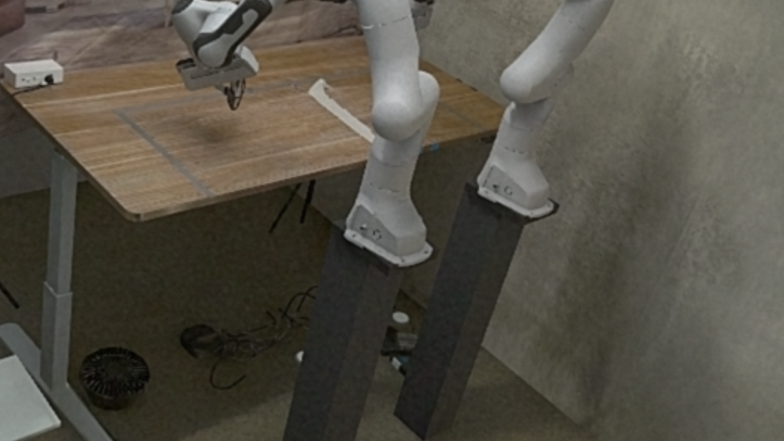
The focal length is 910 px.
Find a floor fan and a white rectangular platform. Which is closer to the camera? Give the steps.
Floor fan: at (106, 376), depth ≈ 272.6 cm
White rectangular platform: at (0, 420), depth ≈ 219.8 cm
Comparison: 219.8 < 272.6
Closer to the camera: white rectangular platform
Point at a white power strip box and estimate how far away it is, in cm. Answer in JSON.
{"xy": [45, 73], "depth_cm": 249.7}
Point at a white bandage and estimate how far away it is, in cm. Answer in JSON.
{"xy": [357, 125], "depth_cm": 271.7}
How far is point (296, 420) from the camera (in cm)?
249.5
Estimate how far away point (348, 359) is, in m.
2.301
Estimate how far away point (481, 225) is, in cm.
252.0
